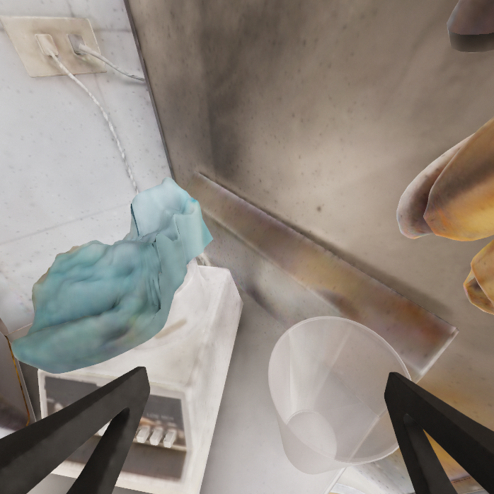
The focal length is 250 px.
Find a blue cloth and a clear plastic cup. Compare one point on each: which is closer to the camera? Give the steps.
Blue cloth: at (81, 286), depth ≈ 17.0 cm
Clear plastic cup: at (328, 377), depth ≈ 24.3 cm
Depths: 17.0 < 24.3
Closer: blue cloth
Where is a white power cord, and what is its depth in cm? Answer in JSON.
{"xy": [42, 38], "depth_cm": 36.5}
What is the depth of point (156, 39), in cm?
34.8
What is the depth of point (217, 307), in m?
0.268
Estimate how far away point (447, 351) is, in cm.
23.4
